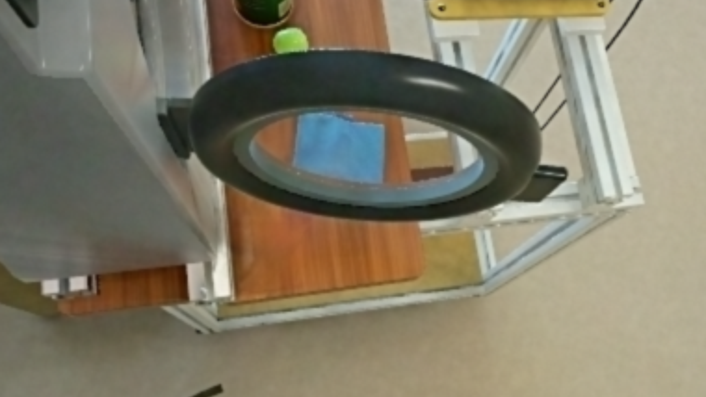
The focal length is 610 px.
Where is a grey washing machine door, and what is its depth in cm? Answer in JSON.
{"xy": [244, 130], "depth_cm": 39.0}
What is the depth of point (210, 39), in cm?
67.7
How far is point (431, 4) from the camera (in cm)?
66.9
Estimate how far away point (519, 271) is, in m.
1.105
